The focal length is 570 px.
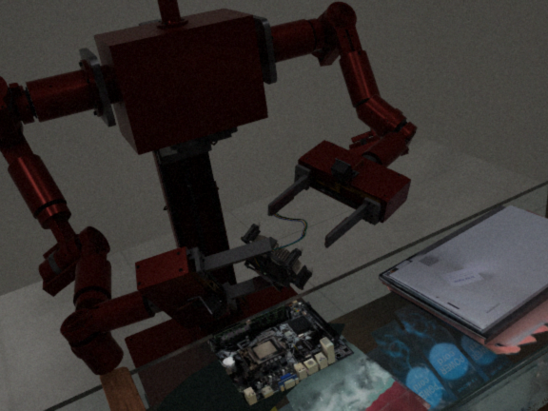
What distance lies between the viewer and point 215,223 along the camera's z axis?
5.360 ft

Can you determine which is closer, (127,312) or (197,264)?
(197,264)

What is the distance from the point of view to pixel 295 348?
912 mm

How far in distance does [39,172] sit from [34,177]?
0.57 inches

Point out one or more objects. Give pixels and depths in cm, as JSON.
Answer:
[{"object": "green ram stick", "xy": [230, 337], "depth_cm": 93.3}, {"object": "motherboard", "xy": [312, 342], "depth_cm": 91.8}, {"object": "computer component", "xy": [282, 351], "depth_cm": 90.1}, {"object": "grey laptop", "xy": [508, 251], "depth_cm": 101.2}]

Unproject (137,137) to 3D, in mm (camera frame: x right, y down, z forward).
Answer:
(-280, -140, 1169)

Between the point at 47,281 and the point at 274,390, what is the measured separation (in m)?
0.496

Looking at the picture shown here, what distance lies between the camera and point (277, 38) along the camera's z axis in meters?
1.273

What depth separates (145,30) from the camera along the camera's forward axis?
117.9 centimetres

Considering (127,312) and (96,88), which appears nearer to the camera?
(127,312)

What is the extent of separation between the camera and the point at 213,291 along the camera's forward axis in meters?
0.803

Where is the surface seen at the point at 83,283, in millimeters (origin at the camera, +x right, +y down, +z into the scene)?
(-310, 128, 929)

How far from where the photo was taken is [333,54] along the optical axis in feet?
4.493

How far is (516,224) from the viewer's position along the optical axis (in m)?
1.088

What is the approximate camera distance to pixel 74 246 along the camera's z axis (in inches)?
41.36

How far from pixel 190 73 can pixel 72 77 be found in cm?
23.1

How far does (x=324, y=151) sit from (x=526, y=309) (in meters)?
0.411

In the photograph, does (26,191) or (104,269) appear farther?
(26,191)
